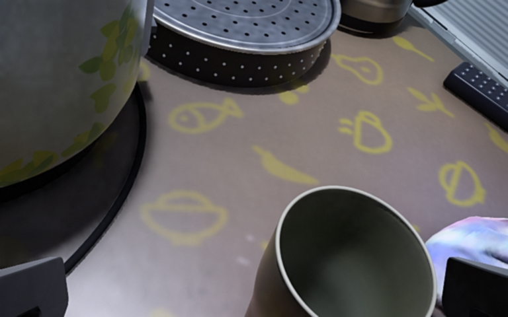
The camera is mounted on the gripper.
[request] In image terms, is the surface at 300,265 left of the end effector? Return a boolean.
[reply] false
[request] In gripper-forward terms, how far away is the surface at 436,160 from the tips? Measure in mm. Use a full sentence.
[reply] The axial distance from the jaws to the surface at 436,160 is 319 millimeters.
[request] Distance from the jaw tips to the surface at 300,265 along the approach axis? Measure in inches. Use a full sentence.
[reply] The approach-axis offset between the TCP and the surface at 300,265 is 5.2 inches.
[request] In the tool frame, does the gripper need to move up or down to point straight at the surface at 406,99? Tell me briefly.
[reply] You'd move down.
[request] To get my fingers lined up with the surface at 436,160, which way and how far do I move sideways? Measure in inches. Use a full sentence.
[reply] To line the gripper up with the surface at 436,160, it needs to move 7.0 inches right.
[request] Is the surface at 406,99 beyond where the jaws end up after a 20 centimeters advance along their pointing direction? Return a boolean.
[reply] true
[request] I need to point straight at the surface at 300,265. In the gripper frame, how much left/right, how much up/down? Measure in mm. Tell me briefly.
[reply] It's 27 millimeters right and 75 millimeters down.
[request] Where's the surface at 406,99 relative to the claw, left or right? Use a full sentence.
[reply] In the photo, the surface at 406,99 is found to the right of the gripper.
